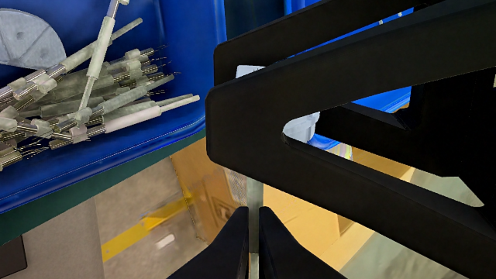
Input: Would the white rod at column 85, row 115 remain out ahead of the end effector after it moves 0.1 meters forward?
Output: No
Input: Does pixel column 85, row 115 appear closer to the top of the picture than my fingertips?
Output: Yes
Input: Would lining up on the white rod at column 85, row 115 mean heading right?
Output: No
